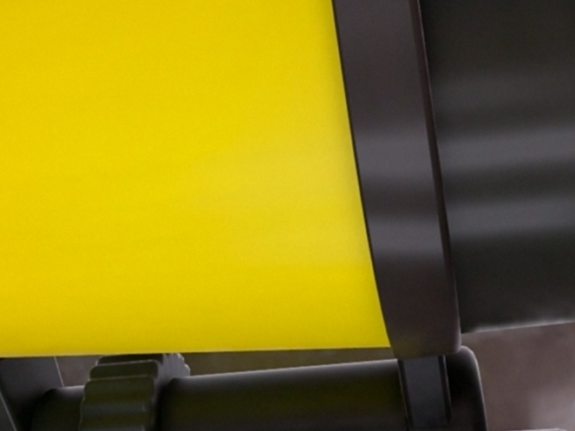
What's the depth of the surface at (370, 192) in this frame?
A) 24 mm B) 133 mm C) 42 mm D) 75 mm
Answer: D) 75 mm
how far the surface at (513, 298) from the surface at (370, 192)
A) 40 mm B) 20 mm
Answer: B) 20 mm
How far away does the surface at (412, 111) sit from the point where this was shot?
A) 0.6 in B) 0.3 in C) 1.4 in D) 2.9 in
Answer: D) 2.9 in
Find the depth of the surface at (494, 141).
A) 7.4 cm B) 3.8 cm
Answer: A) 7.4 cm
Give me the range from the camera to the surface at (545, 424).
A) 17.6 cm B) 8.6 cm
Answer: A) 17.6 cm
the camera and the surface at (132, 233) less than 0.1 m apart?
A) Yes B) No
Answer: A) Yes
